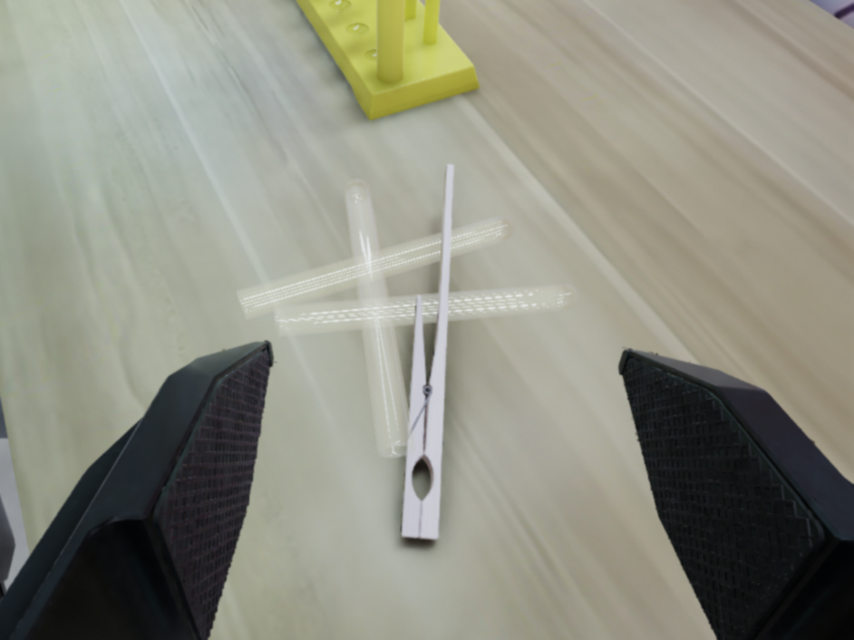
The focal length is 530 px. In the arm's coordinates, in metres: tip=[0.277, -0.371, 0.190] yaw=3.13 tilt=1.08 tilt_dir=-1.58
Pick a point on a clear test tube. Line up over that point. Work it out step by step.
Clear test tube: pixel (390, 431)
Spot straight below the gripper: (412, 493)
Gap right in the picture ≈ -0.010 m
Gap up in the picture ≈ 0.020 m
Picture right, in the arm's axes = (cos(yaw), sin(yaw)) = (cos(3.13), sin(3.13)) = (-1.000, 0.012)
Picture up, in the arm's axes = (-sin(yaw), cos(yaw)) = (-0.012, -1.000)
Move = gap right * picture right + gap up * picture up = -0.010 * (-1.000, 0.012) + 0.020 * (-0.012, -1.000) = (0.010, -0.020) m
New position = tip + move = (0.277, -0.371) + (0.010, -0.020) = (0.287, -0.391) m
Length of the move = sqrt(0.010^2 + (-0.020)^2) = 0.022 m
Lined up to begin with (within 0.02 m)? 0.022 >= 0.02, so no
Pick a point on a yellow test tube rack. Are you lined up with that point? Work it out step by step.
Yellow test tube rack: pixel (392, 57)
Spot straight below the gripper: (412, 493)
Gap right in the picture ≈ -0.017 m
Gap up in the picture ≈ 0.254 m
Picture right, in the arm's axes = (cos(yaw), sin(yaw)) = (cos(3.13), sin(3.13)) = (-1.000, 0.012)
Picture up, in the arm's axes = (-sin(yaw), cos(yaw)) = (-0.012, -1.000)
Move = gap right * picture right + gap up * picture up = -0.017 * (-1.000, 0.012) + 0.254 * (-0.012, -1.000) = (0.014, -0.254) m
New position = tip + move = (0.277, -0.371) + (0.014, -0.254) = (0.291, -0.625) m
Length of the move = sqrt(0.014^2 + (-0.254)^2) = 0.254 m
Lined up (within 0.02 m)? 0.254 >= 0.02, so no
